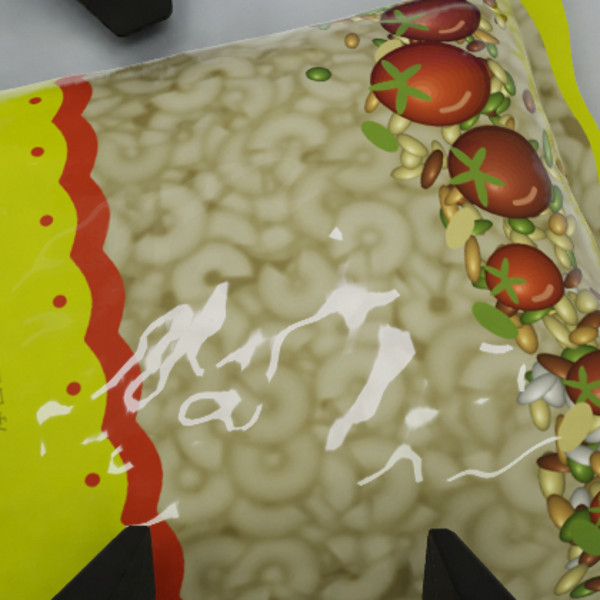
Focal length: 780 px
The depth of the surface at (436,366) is 13.4 centimetres.
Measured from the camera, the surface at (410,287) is 13.7 centimetres away.
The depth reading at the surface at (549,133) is 16.6 centimetres.
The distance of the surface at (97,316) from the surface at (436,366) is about 5.9 centimetres.
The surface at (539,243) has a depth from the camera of 14.5 centimetres.
